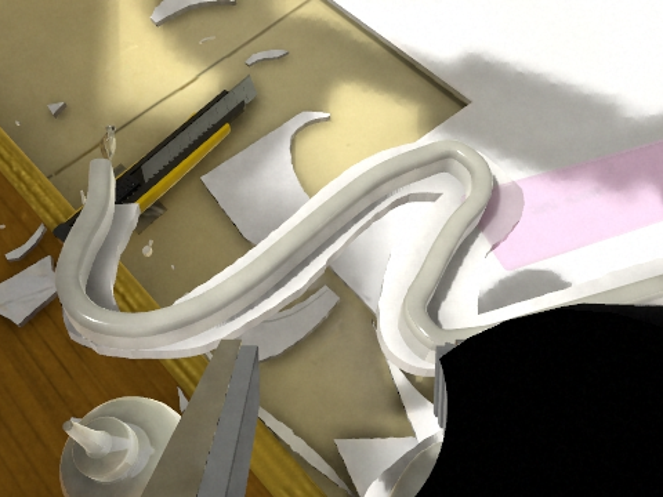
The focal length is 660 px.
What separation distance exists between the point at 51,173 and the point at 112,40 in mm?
127

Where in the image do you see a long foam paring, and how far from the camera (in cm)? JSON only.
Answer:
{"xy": [283, 434], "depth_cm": 34.5}

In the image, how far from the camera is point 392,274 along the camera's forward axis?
18.6 centimetres

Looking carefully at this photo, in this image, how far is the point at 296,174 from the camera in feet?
1.421

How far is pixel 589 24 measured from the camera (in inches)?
18.79

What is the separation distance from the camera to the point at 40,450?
13.77 inches

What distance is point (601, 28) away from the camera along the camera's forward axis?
1.557ft

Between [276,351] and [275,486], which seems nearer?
[275,486]

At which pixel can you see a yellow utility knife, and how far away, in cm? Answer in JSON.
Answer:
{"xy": [180, 155], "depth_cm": 42.9}

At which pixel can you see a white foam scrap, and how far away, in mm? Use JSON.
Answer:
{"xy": [8, 297], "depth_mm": 390}

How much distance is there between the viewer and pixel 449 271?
0.618ft

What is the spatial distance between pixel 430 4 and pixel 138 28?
224 mm

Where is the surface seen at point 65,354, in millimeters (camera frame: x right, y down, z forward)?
(-154, 61, 377)

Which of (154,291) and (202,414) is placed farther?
(154,291)

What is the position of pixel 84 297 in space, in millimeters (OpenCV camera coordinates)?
(-60, 12, 160)

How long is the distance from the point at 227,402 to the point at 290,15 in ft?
1.520

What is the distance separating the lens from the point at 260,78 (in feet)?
1.565

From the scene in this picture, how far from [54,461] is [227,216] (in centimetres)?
17.3

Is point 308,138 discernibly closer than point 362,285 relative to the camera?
No

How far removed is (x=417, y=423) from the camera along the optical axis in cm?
33.1

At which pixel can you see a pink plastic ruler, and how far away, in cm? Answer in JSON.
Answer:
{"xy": [515, 221], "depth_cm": 20.1}

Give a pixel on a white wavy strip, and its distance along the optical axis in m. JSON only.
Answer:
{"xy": [405, 314], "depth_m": 0.169}
